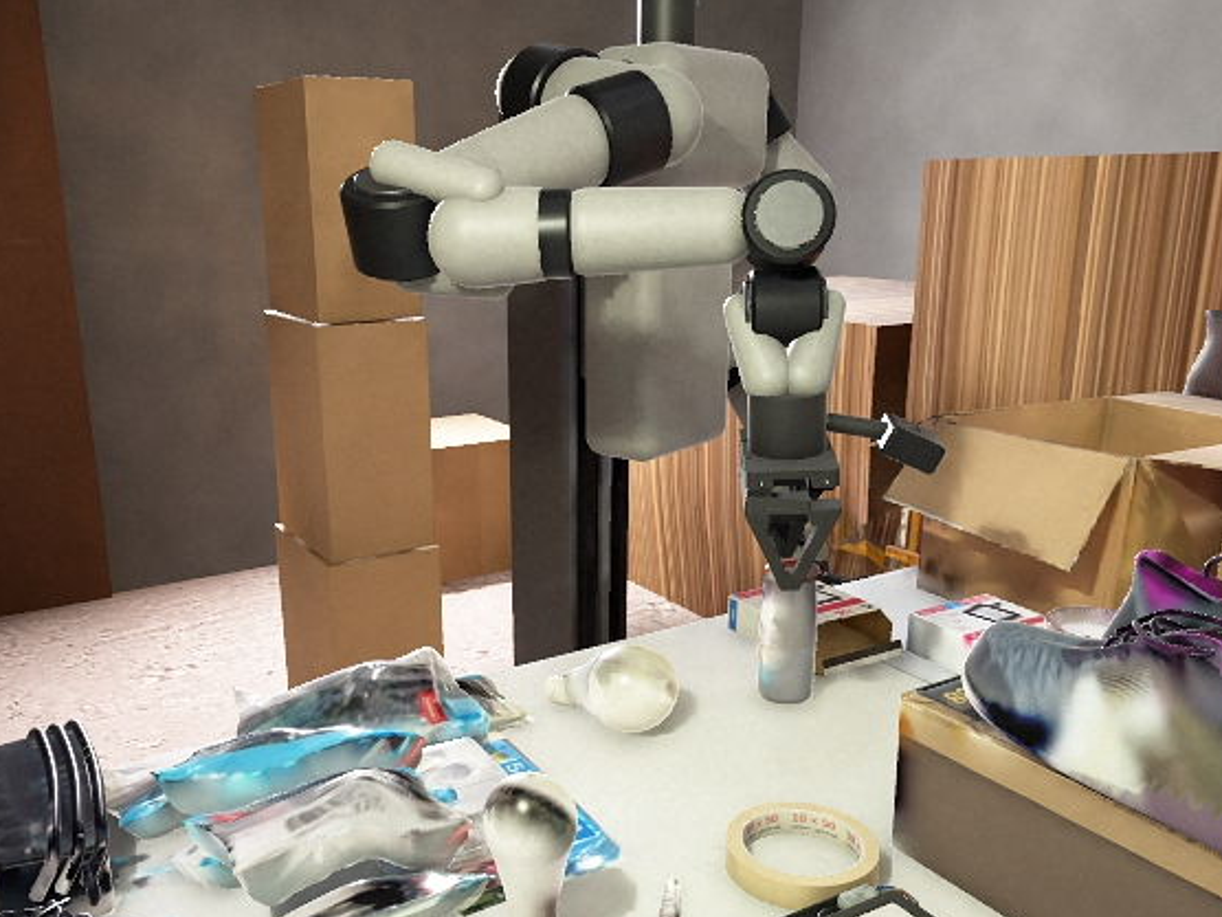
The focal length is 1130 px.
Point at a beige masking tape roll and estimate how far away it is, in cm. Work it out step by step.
Pixel: (867, 854)
Opposite edges: (725, 855), (879, 855)
Apparent size = 879 - 725 = 154 px
Physical size ≈ 9.7 cm
Depth = focal length * physical size / apparent size = 1130 * 9.7 / 154 = 71.2 cm
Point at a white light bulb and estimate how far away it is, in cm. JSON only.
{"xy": [526, 860], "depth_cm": 61.5}
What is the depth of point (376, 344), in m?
2.08
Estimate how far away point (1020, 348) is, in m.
2.08
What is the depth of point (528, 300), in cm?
127.7
